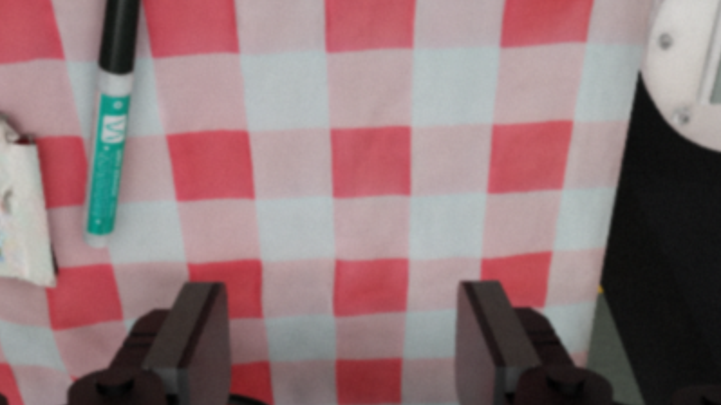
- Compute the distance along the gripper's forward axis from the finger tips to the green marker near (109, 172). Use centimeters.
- 28.3cm
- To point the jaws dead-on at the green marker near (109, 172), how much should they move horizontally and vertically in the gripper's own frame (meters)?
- 0.115m to the left; 0.039m down
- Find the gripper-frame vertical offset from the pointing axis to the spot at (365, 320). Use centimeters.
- 14.0cm down
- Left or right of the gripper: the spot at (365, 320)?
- right
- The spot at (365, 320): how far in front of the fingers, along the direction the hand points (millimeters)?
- 335mm
